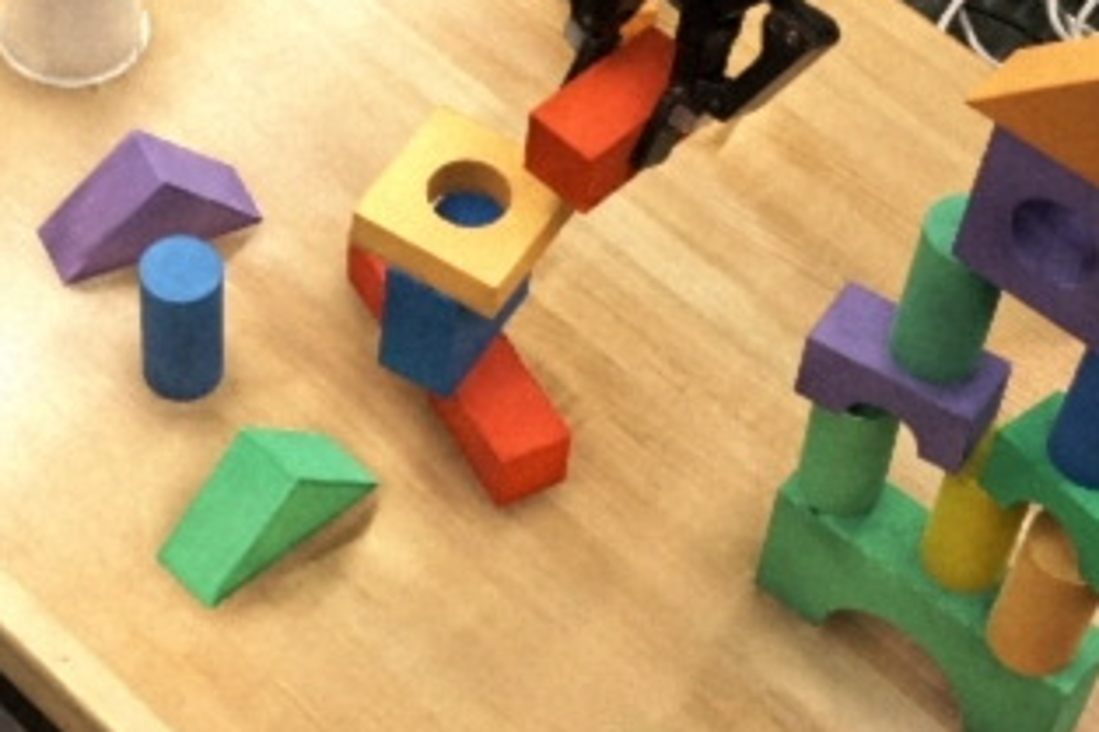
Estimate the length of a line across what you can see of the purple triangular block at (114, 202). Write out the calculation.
Real span ≈ 10.4 cm
Edges: (35, 229), (233, 164)
Span in the image = sqrt((233 - 35)^2 + (229 - 164)^2) = 208 px
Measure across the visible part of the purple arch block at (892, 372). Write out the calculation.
Real span ≈ 8.2 cm
Edges: (812, 331), (991, 423)
Span in the image = sqrt((991 - 812)^2 + (423 - 331)^2) = 201 px
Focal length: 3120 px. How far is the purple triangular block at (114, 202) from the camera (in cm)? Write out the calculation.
Depth = focal length * real span / span in the image = 3120 * 10.4 / 208 = 156.0 cm
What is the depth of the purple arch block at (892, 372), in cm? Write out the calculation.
Depth = focal length * real span / span in the image = 3120 * 8.2 / 201 = 127.3 cm
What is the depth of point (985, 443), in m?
1.278
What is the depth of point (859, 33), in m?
1.623
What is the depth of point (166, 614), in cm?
138.7
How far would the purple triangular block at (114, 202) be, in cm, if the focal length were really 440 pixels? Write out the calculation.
Depth = focal length * real span / span in the image = 440 * 10.4 / 208 = 22.0 cm
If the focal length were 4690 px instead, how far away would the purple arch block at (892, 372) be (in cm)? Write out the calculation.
Depth = focal length * real span / span in the image = 4690 * 8.2 / 201 = 191.3 cm
